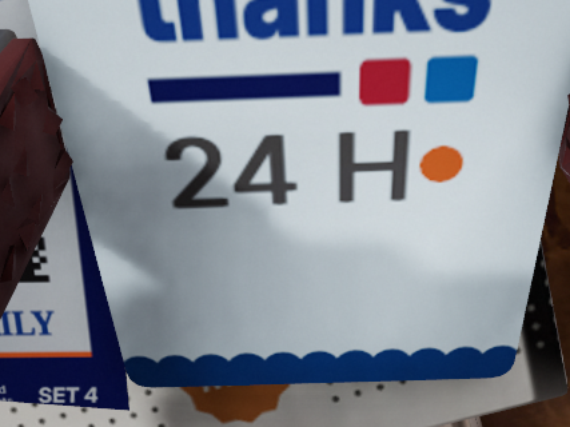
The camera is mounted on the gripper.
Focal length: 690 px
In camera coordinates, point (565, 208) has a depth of 0.285 m.
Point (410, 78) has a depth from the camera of 0.071 m.
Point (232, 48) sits 0.070 m from the camera.
